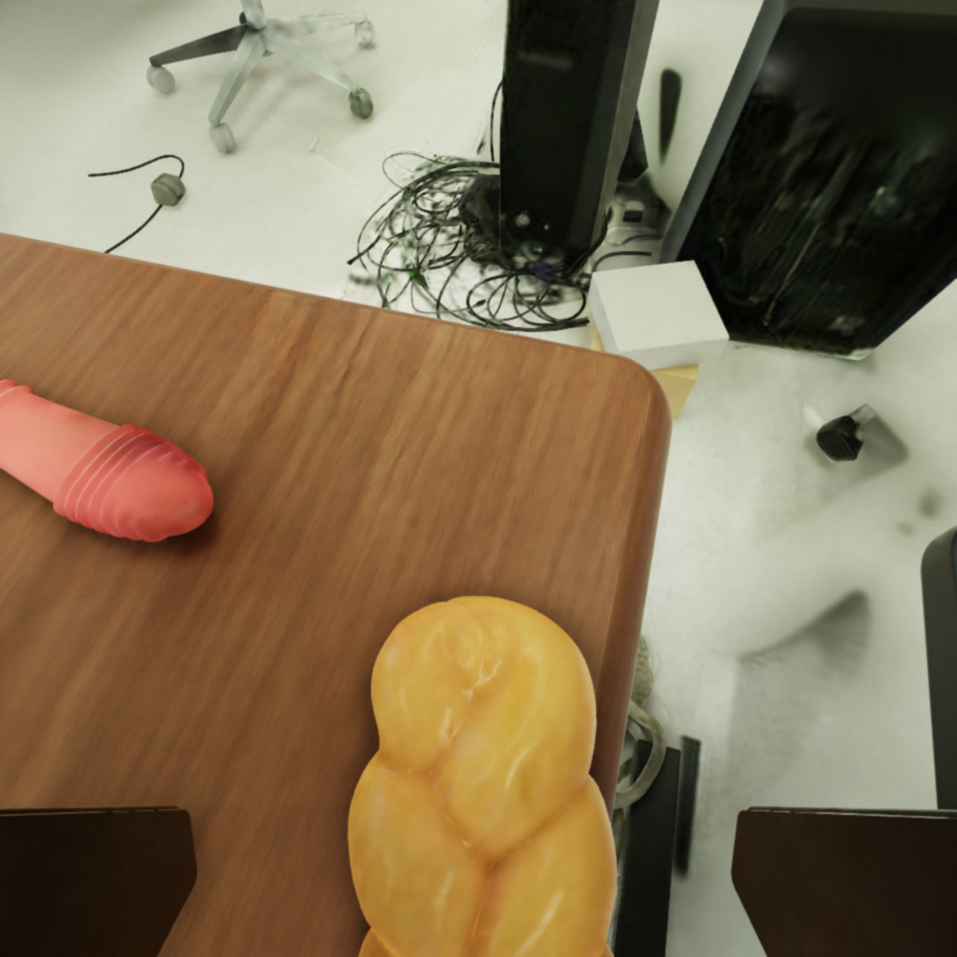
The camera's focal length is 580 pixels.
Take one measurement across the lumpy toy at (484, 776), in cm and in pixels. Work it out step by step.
Physical span ≈ 3.5 cm
Opposite edges: (360, 776), (590, 776)
Apparent span = 590 - 360 = 230 px
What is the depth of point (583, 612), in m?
0.12
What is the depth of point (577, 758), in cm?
8.4
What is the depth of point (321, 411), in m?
0.14
